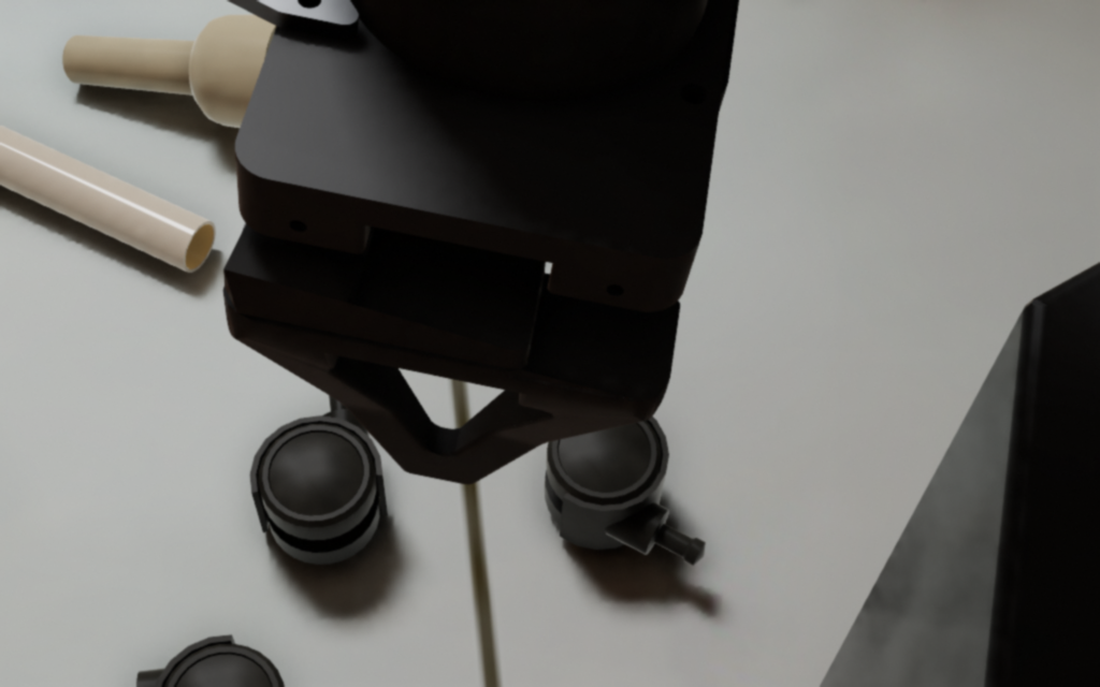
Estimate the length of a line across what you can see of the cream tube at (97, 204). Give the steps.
Real size: about 1.9 cm
Edges: (88, 226), (111, 176)
Apparent size = sqrt((111 - 88)^2 + (226 - 176)^2) = 55 px
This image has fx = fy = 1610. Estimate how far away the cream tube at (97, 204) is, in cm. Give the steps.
Distance from the camera = focal length * real size / apparent size = 1610 * 1.9 / 55 = 55.6 cm
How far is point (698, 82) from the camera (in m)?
0.23
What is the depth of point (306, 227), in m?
0.22
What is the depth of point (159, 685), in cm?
43.6
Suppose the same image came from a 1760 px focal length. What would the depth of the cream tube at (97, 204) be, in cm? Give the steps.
Distance from the camera = focal length * real size / apparent size = 1760 * 1.9 / 55 = 60.8 cm
